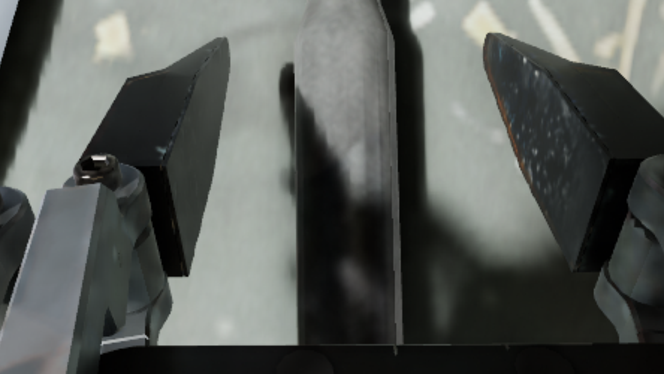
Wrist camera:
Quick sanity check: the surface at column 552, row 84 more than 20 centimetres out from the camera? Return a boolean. false
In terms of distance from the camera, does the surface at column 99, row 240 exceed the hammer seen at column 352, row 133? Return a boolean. false
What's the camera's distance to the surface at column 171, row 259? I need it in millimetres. 84 millimetres
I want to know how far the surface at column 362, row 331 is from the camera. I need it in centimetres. 12.0 centimetres
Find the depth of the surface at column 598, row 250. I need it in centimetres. 8.5 centimetres
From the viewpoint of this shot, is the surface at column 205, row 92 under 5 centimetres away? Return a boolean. false
